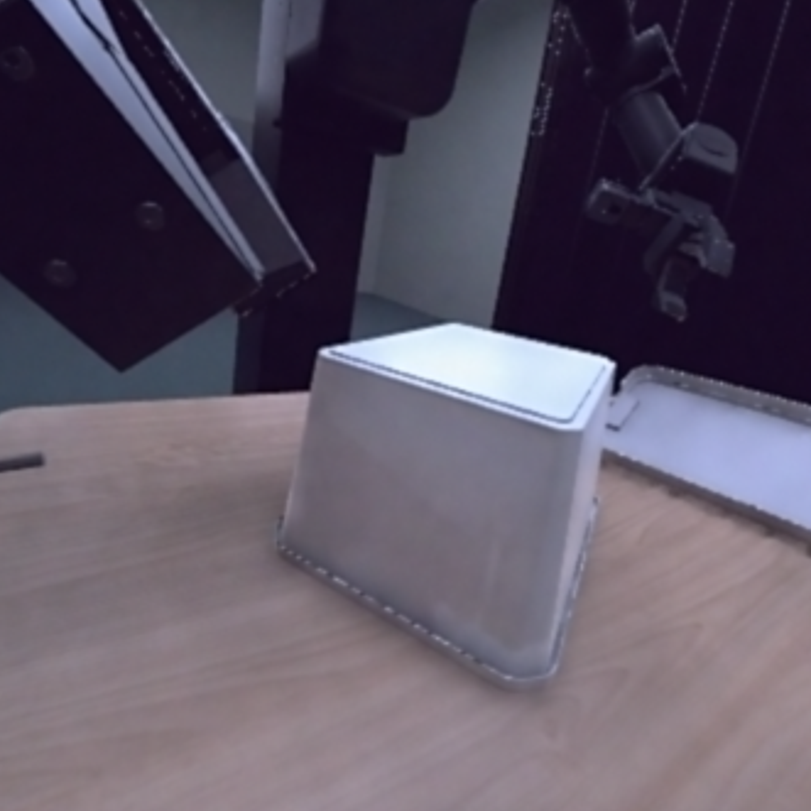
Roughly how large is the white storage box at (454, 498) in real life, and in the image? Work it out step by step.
Physical span: about 20.0 cm
Edges: (296, 459), (590, 533)
Span in the image = sqrt((590 - 296)^2 + (533 - 459)^2) = 303 px
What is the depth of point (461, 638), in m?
0.224
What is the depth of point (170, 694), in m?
0.189
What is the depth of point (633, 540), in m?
0.352
